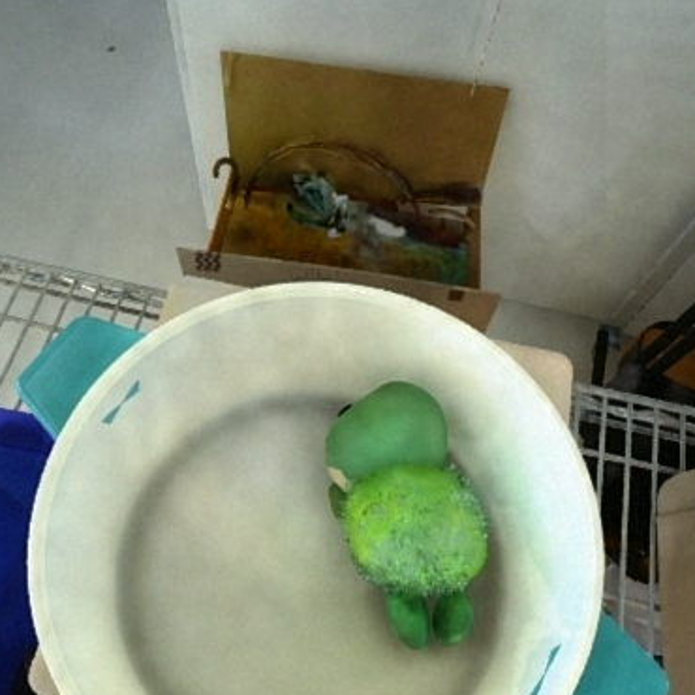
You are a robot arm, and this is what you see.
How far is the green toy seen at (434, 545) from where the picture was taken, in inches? 6
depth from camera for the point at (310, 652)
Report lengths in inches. 7
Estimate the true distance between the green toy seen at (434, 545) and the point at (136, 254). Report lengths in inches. 53
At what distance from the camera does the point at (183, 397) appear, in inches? 7
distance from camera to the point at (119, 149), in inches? 61
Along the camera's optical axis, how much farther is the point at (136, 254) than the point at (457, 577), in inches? 49
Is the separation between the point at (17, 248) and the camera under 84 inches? Yep
